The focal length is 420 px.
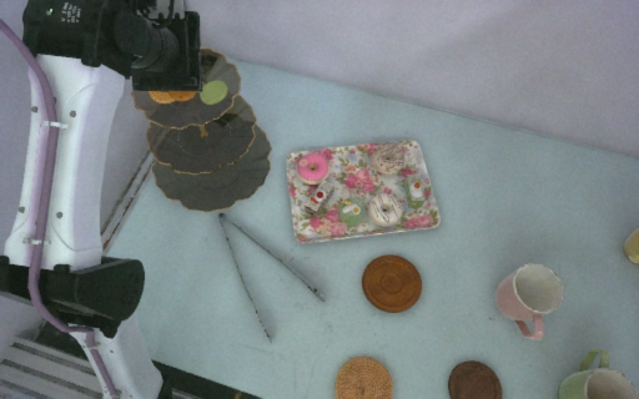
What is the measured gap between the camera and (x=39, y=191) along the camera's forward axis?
35.6 centimetres

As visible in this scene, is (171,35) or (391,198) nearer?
(171,35)

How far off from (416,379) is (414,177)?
38.9 centimetres

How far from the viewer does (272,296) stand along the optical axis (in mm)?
802

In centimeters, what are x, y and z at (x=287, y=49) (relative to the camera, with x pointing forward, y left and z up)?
(99.0, 7.4, 35.1)

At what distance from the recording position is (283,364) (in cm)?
74.8

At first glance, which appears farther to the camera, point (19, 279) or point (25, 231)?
point (19, 279)

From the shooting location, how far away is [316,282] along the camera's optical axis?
816mm

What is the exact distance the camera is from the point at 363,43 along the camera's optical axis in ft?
2.975

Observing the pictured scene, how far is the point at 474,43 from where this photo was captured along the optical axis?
82.5cm

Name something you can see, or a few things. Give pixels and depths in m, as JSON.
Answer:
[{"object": "green sweet", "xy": [351, 210], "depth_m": 0.844}, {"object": "reddish brown wooden coaster", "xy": [383, 279], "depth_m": 0.817}, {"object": "pink cup", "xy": [538, 293], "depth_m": 0.770}]

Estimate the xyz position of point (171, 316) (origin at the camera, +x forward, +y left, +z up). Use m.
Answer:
(0.783, 0.273, -0.215)

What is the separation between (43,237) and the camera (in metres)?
0.351

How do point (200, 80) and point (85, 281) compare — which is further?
point (200, 80)

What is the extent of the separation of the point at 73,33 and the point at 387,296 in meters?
0.643

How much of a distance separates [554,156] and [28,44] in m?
0.979

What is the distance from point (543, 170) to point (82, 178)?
904 millimetres

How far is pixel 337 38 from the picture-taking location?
91.6cm
